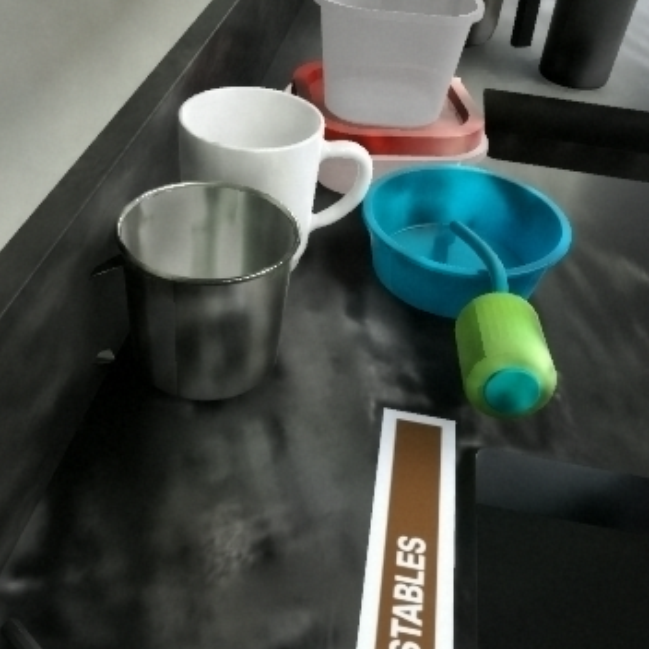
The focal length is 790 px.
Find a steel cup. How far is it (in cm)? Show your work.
Location: (174, 240)
Edges: (167, 394), (210, 180)
Span in pixels = sqrt((210 - 167)^2 + (394 - 180)^2) = 218 px
Real span ≈ 10.7 cm
Depth = focal length * real span / span in pixels = 790 * 10.7 / 218 = 38.8 cm
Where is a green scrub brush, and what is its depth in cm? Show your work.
Location: (511, 369)
Edges: (455, 323), (535, 311)
Span in pixels = sqrt((535 - 455)^2 + (323 - 311)^2) = 81 px
Real span ≈ 3.6 cm
Depth = focal length * real span / span in pixels = 790 * 3.6 / 81 = 35.1 cm
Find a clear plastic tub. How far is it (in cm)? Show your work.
Location: (369, 80)
Edges: (322, 38), (460, 52)
Span in pixels = sqrt((460 - 322)^2 + (52 - 38)^2) = 139 px
Real span ≈ 8.6 cm
Depth = focal length * real span / span in pixels = 790 * 8.6 / 139 = 48.9 cm
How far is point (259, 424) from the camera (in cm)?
37.0
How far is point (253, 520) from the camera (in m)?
0.328
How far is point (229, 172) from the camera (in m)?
0.402
